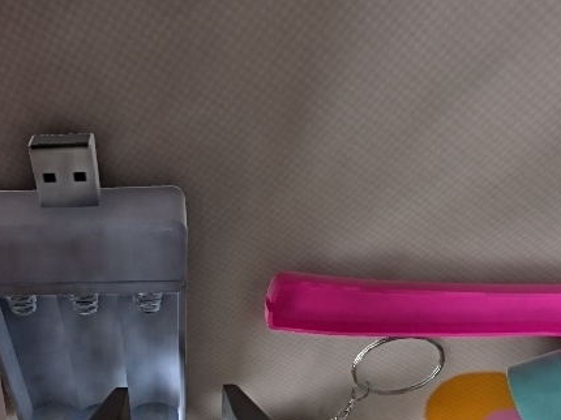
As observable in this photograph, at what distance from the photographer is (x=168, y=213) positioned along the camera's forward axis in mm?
100

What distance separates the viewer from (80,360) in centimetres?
12.3

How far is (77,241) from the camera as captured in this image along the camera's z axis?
0.306 feet

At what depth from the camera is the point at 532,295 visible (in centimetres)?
13.7

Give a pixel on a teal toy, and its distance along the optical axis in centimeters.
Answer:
(551, 382), 13.2 centimeters

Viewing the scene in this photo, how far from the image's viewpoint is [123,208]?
100 millimetres

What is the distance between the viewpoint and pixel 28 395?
0.12m

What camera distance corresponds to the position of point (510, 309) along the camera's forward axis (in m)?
0.14
